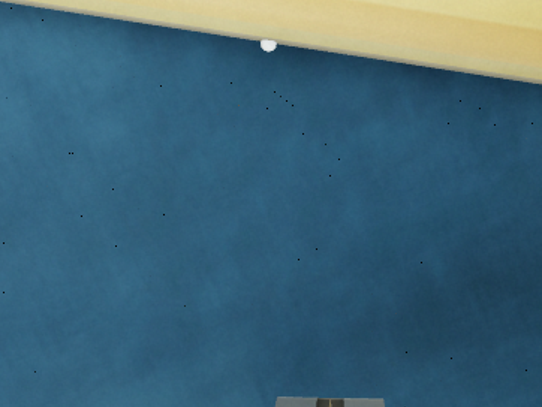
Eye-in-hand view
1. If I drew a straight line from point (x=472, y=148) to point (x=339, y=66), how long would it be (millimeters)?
A string stretched from point (x=472, y=148) to point (x=339, y=66) would measure 32mm.
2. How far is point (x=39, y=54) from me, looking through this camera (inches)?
From the lens, point (x=39, y=54) is about 9.2in away.
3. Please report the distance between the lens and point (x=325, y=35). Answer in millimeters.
Point (x=325, y=35) appears at a camera distance of 233mm.
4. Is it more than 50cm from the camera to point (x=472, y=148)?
No.
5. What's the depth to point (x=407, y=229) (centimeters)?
In camera coordinates, point (x=407, y=229) has a depth of 24.4cm.
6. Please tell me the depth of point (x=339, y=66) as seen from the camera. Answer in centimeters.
The range from the camera to point (x=339, y=66) is 24.0cm.
